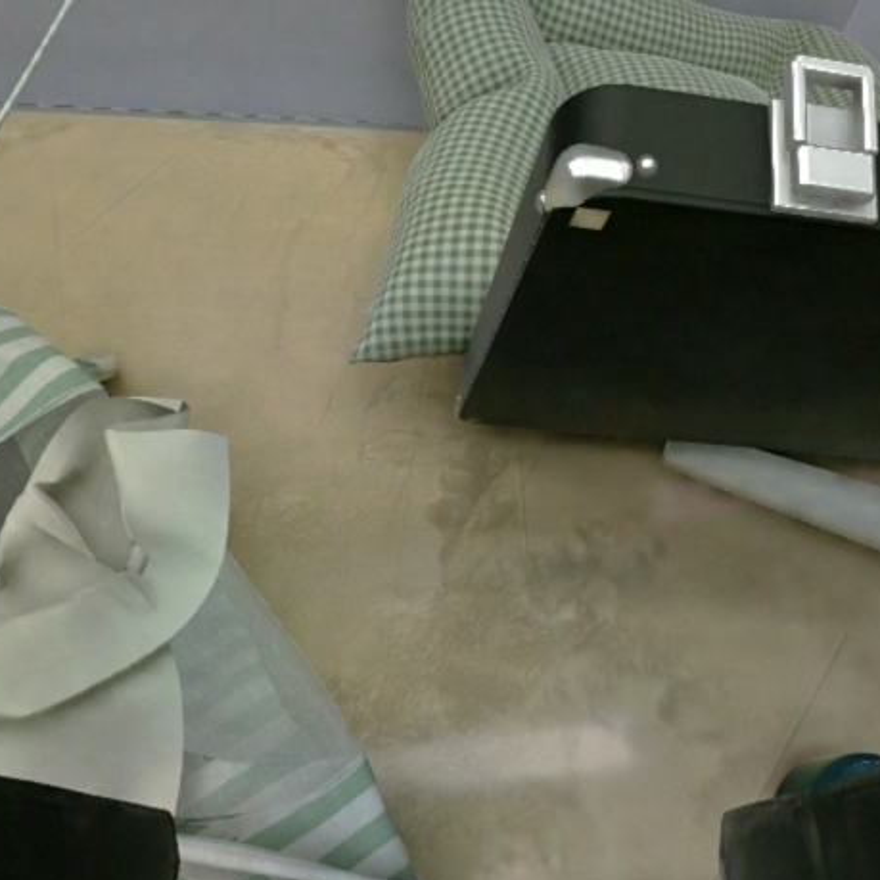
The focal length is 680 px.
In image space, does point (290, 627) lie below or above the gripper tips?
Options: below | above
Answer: above
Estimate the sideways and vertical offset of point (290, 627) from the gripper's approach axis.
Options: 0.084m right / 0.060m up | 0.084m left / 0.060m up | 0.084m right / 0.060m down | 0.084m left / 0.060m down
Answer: 0.084m left / 0.060m down
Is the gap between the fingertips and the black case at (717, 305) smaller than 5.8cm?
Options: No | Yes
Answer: No
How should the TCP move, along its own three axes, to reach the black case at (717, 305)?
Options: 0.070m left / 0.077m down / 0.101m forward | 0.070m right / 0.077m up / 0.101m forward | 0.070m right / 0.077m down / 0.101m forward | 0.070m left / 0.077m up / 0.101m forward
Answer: 0.070m right / 0.077m up / 0.101m forward
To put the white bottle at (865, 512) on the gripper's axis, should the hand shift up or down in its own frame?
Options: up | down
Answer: down
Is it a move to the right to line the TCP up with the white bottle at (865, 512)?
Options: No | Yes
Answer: Yes
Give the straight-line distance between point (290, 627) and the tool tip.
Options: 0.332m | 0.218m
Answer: 0.218m
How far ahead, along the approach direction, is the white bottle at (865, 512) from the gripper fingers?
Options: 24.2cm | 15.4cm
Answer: 24.2cm
